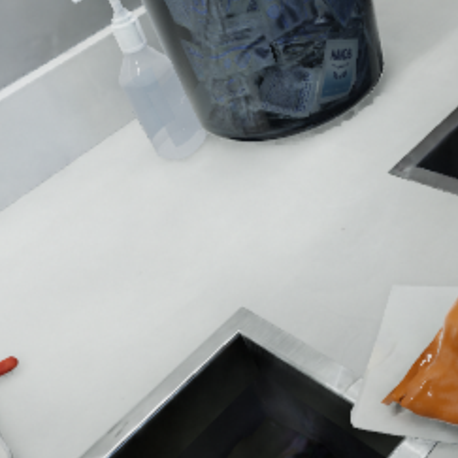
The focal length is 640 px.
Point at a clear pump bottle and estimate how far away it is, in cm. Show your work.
Pixel: (179, 138)
Edges: (132, 47), (186, 156)
Apparent size = √((186 − 132)² + (156 − 47)²) = 122 px
True size ≈ 11.6 cm
Depth = focal length × true size / apparent size = 640 × 11.6 / 122 = 60.9 cm
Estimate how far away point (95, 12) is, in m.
0.700
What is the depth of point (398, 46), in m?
0.726
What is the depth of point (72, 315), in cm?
53.1
